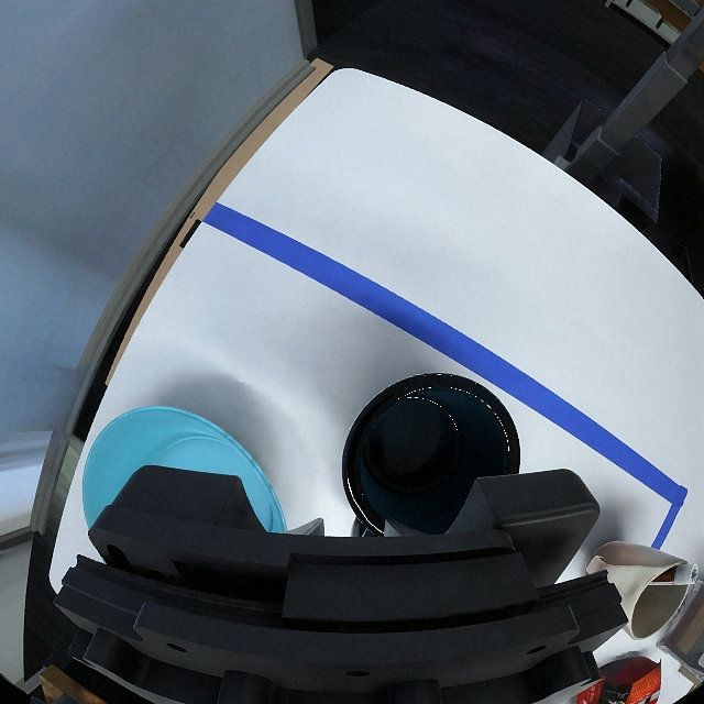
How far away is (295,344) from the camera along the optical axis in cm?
27.9

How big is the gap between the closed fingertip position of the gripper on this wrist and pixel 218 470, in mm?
162

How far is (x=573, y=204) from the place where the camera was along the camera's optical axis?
294 millimetres

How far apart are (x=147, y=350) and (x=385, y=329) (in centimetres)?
21.5

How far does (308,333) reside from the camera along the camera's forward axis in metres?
0.280

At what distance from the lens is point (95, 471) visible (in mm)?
209

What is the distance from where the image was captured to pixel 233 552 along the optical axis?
1.37 inches

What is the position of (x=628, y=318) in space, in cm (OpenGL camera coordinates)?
(28.9, 3.5, -27.9)

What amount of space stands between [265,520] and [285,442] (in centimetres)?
7.0

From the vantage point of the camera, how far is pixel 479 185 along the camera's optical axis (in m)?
0.295

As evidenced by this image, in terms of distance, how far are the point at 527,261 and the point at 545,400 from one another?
5.07 inches

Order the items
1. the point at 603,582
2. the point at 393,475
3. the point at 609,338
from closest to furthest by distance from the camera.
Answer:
the point at 603,582, the point at 393,475, the point at 609,338

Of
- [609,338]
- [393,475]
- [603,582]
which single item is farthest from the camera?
[609,338]

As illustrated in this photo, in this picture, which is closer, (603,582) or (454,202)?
(603,582)

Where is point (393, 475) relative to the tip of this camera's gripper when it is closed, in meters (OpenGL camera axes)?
(0.031, -0.015, -0.109)

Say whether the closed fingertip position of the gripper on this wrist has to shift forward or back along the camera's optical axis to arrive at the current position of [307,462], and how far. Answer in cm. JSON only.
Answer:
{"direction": "forward", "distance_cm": 12.1}

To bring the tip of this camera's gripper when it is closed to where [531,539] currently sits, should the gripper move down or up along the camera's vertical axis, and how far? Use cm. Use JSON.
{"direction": "up", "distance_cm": 5.3}

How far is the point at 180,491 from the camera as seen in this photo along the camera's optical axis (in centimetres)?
4.5

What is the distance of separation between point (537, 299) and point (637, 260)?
0.534 ft

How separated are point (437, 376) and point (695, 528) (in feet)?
1.529

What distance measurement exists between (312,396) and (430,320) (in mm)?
114

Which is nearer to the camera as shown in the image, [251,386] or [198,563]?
[198,563]

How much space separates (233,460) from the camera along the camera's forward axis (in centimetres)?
26.3

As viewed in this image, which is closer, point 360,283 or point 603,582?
point 603,582

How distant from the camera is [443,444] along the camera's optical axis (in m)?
0.259

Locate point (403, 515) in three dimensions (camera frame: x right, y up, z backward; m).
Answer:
(0.033, -0.105, -0.204)

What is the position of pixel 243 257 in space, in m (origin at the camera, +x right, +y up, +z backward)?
(-0.096, 0.083, -0.288)
